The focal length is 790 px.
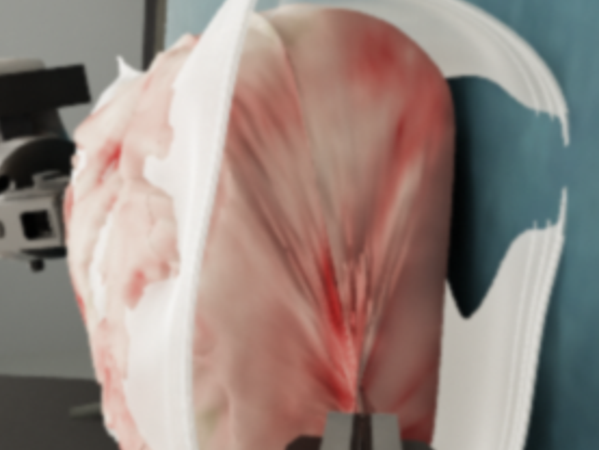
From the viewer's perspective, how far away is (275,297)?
16.9 centimetres

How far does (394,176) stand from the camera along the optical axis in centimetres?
18.4

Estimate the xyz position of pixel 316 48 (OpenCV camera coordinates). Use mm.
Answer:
(4, -43, 190)

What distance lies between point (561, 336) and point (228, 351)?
0.071m

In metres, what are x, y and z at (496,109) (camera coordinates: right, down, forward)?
(0.048, -0.028, 0.187)

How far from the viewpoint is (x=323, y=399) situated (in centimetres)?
17.2

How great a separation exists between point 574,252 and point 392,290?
40 millimetres

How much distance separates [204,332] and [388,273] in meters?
0.042

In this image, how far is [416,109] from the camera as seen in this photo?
19.3 cm

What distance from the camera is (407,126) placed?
0.190 meters

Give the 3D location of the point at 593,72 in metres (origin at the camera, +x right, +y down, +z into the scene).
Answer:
(0.059, -0.031, 0.153)

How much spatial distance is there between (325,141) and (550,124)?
5.0cm

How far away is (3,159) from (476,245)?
355 mm

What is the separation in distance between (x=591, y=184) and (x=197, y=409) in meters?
0.096

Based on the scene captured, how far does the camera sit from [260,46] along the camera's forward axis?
0.623 ft

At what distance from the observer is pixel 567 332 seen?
16.3cm

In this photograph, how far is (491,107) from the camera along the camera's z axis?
0.620 feet

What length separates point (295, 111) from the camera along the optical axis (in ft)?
0.595
